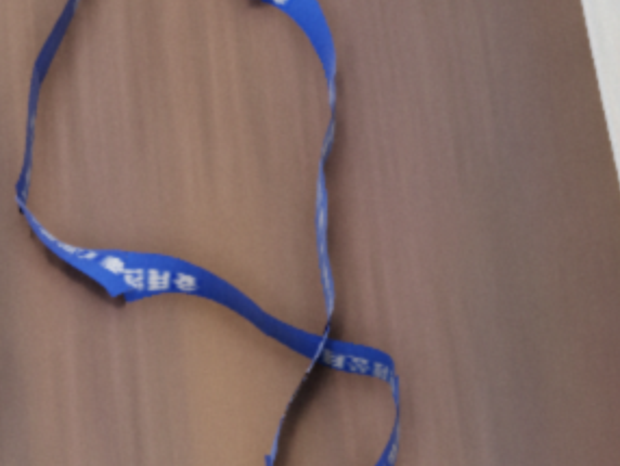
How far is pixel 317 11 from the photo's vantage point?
983mm

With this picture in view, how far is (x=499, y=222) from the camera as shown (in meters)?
0.957

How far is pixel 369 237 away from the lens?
0.955m

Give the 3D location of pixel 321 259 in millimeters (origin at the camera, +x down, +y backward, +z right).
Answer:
(8, -940, 4)

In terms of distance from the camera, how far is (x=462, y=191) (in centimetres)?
96.2

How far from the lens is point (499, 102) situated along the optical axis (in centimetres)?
97.7

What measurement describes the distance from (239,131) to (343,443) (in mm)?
110

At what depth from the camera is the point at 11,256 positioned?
95.3 cm

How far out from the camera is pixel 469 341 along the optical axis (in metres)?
0.937

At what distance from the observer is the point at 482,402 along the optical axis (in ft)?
3.043

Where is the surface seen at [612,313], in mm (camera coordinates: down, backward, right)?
(24, -941, 89)

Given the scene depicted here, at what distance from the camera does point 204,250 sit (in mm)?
953

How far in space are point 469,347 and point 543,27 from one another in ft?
0.374

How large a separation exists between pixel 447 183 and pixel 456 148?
12 millimetres

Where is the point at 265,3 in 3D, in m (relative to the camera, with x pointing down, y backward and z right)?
(-0.072, -0.996, -0.014)
